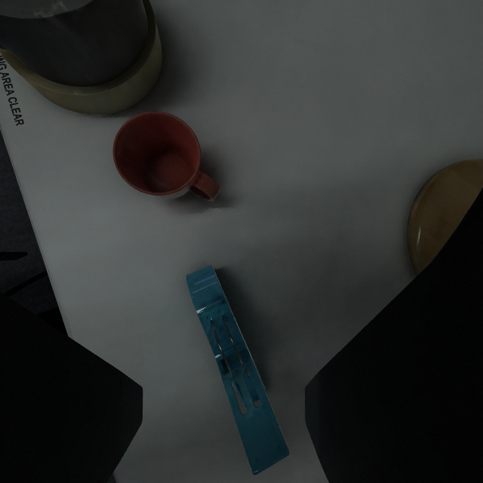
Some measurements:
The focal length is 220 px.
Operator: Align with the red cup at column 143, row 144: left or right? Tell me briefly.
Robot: Left, judging by the image.
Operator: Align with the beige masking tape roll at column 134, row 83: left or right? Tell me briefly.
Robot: Left, judging by the image.
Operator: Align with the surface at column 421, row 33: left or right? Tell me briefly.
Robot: Right, judging by the image.
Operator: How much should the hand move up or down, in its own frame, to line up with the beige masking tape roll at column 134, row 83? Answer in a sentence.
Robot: Shift 0.183 m up.
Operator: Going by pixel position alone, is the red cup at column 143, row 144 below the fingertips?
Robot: No.
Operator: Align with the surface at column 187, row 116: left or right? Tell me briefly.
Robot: Left, judging by the image.
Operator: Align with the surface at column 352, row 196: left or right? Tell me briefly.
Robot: Right, judging by the image.
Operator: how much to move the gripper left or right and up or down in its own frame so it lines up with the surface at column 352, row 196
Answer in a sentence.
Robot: Go 0.113 m right and 0.103 m up.
